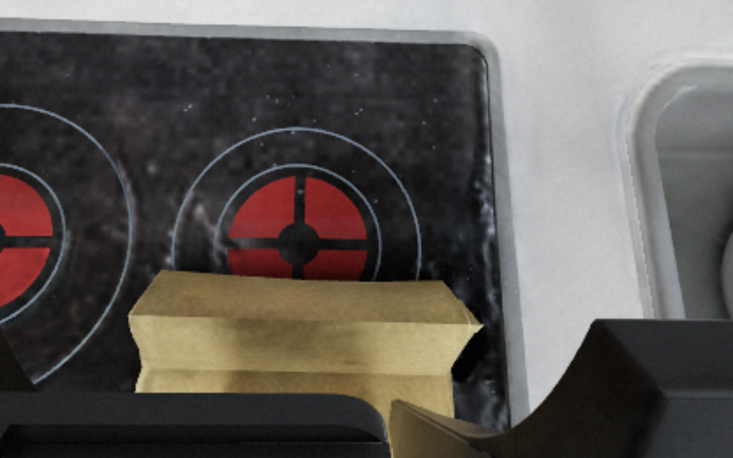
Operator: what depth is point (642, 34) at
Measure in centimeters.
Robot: ~21.1 centimeters.
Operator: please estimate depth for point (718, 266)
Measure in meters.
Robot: ~0.268 meters.
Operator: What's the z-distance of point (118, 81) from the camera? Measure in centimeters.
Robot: ~17.8 centimeters.
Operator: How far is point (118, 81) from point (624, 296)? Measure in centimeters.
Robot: ~21.5 centimeters.
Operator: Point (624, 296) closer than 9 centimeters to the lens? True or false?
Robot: False.
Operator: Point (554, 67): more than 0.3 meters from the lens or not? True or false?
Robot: False.
